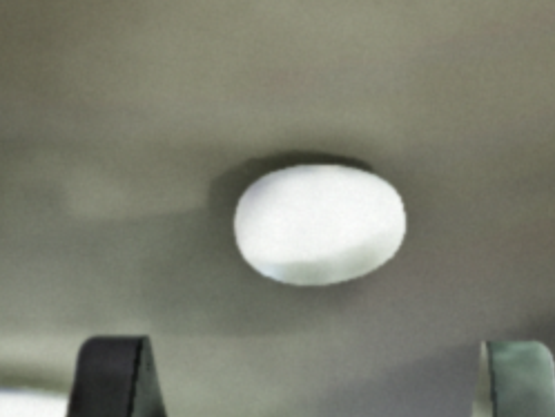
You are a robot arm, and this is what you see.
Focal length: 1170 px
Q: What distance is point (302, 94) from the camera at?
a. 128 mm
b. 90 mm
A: a
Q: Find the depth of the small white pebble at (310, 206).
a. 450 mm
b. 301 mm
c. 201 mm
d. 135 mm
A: d
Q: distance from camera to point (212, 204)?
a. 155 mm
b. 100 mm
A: a
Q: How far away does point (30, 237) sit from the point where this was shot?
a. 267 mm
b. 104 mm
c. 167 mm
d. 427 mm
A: c
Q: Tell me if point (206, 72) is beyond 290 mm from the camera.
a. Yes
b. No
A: b
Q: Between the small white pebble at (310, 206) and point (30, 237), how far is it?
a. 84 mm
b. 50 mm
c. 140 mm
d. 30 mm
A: b
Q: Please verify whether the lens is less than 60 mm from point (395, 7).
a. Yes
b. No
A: b
